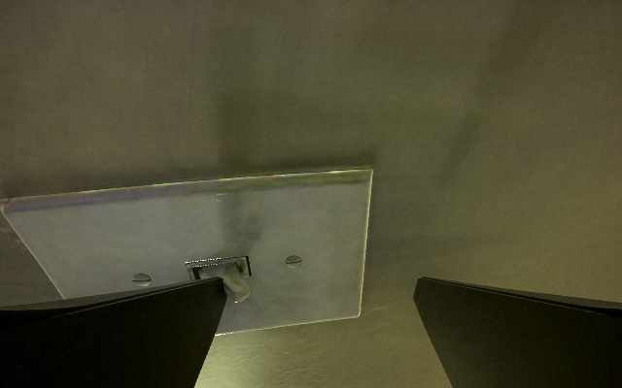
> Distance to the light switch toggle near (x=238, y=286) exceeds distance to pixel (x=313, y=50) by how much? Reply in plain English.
Subtracting the depth of pixel (x=313, y=50) from that of the light switch toggle near (x=238, y=286) gives 2.1 centimetres.
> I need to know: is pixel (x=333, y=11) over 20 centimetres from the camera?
nope
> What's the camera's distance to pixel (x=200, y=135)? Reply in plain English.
The range from the camera to pixel (x=200, y=135) is 8.5 centimetres.
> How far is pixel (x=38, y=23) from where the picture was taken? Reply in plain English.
The estimated depth of pixel (x=38, y=23) from the camera is 6.7 centimetres.
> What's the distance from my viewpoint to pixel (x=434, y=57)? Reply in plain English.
In this image, the depth of pixel (x=434, y=57) is roughly 8.3 centimetres.
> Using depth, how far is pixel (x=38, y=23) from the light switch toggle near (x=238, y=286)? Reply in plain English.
distance from pixel (x=38, y=23) to the light switch toggle near (x=238, y=286) is roughly 9.4 centimetres
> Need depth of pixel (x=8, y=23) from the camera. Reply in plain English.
Measured from the camera, pixel (x=8, y=23) is 6.7 centimetres away.
